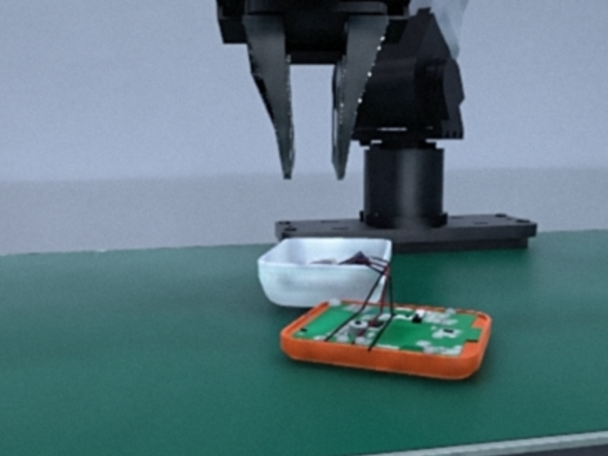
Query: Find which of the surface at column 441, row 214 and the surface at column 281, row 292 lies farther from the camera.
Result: the surface at column 441, row 214
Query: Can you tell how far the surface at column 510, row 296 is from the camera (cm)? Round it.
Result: 33 cm
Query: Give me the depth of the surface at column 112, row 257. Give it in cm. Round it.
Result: 46 cm
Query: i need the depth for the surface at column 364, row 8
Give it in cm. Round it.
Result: 31 cm
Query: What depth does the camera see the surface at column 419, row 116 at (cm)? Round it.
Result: 42 cm
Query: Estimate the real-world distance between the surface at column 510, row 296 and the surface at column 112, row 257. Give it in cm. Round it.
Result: 29 cm
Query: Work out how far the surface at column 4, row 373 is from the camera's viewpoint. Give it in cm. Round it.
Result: 23 cm
